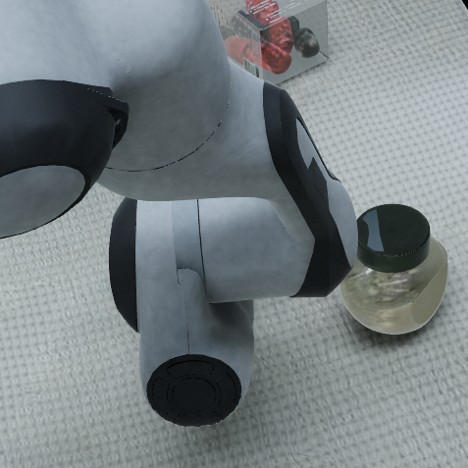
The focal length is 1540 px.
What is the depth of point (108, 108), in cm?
76.7
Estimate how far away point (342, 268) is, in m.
1.127
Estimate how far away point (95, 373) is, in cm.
132.1
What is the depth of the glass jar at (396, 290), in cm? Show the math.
Actual size: about 9.3 cm
Edges: (345, 306), (449, 274)
Size in pixels = sqrt((449 - 345)^2 + (306 - 274)^2) = 109 px
Depth = focal length * actual size / size in pixels = 1540 * 9.3 / 109 = 131.4 cm
